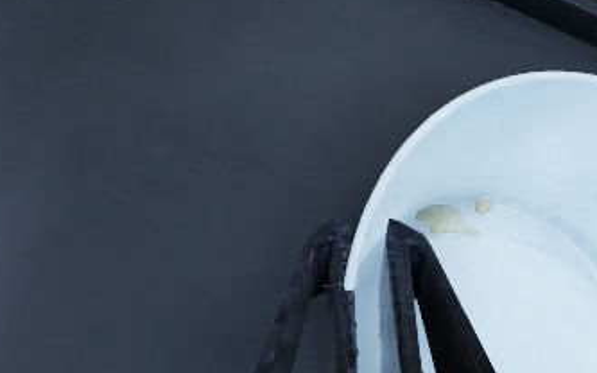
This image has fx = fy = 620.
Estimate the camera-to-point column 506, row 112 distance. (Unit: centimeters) 13.3 cm
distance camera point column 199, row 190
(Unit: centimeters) 15.9 cm
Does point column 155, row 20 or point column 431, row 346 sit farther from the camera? point column 155, row 20
